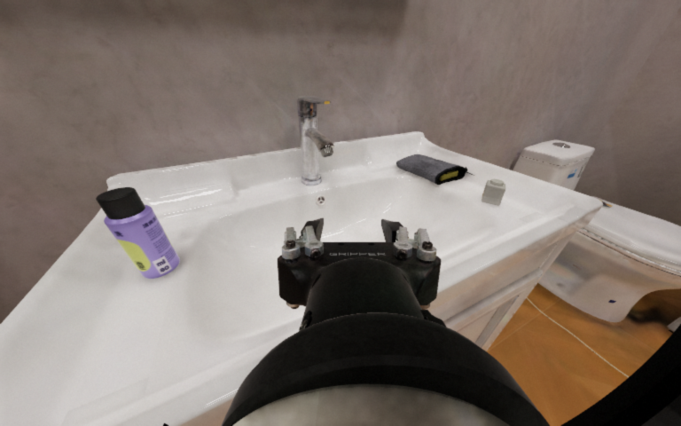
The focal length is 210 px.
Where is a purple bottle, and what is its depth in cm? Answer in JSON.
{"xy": [153, 254], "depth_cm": 27.6}
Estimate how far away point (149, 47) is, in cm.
37.7
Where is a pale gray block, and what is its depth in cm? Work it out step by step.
Position in the image: (491, 195)
Opposite edges: (490, 204), (498, 179)
Span in pixels = sqrt((498 - 490)^2 + (204 - 179)^2) = 26 px
Physical span: about 5.1 cm
Depth = focal length * physical span / span in pixels = 210 * 5.1 / 26 = 41.2 cm
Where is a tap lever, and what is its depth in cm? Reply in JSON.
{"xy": [303, 104], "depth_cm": 43.3}
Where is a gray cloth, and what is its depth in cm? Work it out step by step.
Position in the image: (420, 168)
Opposite edges: (398, 160), (461, 178)
Span in pixels = sqrt((461 - 398)^2 + (178 - 160)^2) = 66 px
Physical span: about 16.8 cm
Depth = focal length * physical span / span in pixels = 210 * 16.8 / 66 = 53.5 cm
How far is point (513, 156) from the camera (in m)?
1.07
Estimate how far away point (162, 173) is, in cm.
43.9
